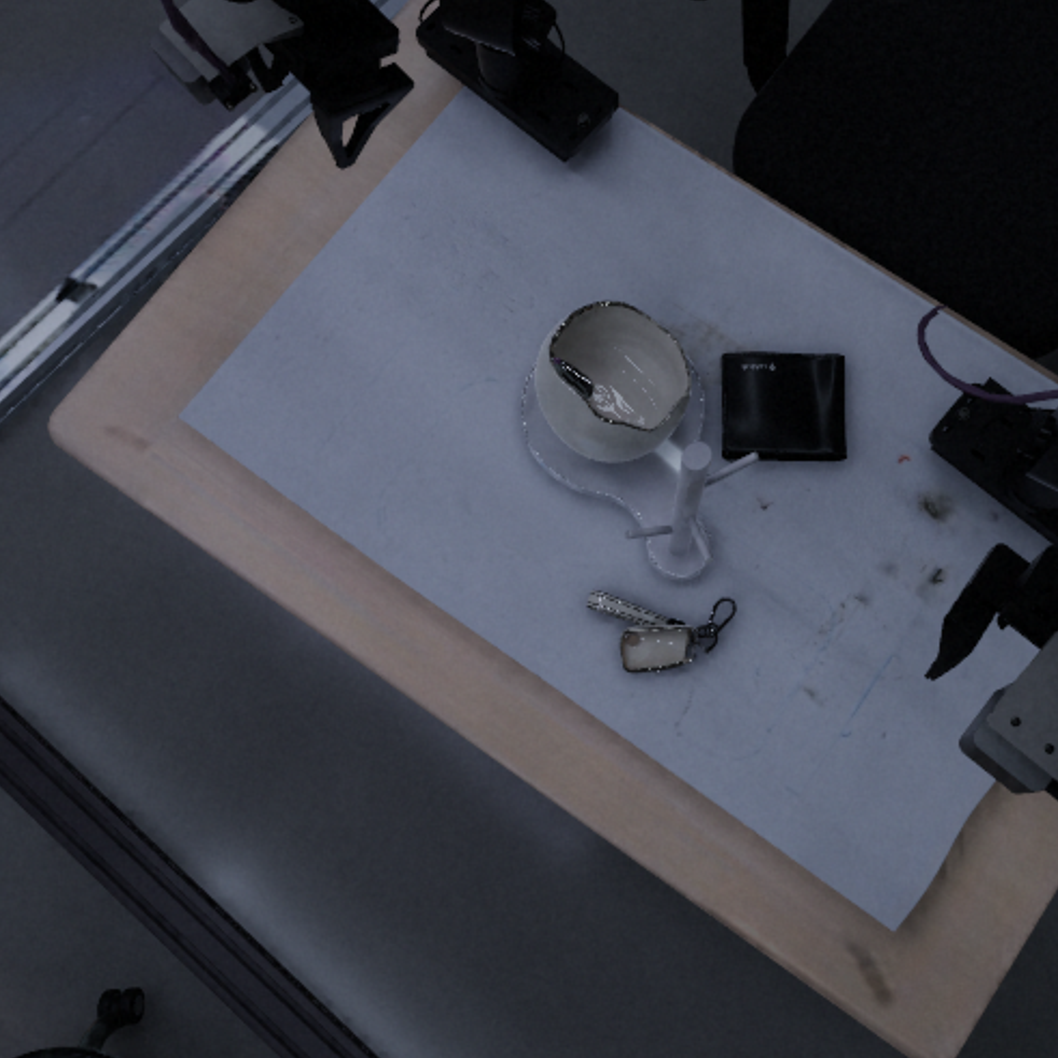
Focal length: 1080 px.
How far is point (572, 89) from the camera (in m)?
1.025
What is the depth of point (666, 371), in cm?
97.2
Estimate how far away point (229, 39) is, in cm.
64.9
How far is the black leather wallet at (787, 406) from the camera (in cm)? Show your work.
Real span ≈ 11.1 cm
Opposite edges: (721, 406), (844, 406)
Apparent span = 844 - 721 = 123 px
Distance = focal length · real span / apparent span = 1080 · 11.1 / 123 = 97.5 cm
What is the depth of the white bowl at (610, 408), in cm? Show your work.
Real span ≈ 13.1 cm
Opposite edges: (556, 325), (667, 437)
Apparent span = √((667 - 556)² + (437 - 325)²) = 158 px
Distance = focal length · real span / apparent span = 1080 · 13.1 / 158 = 89.5 cm
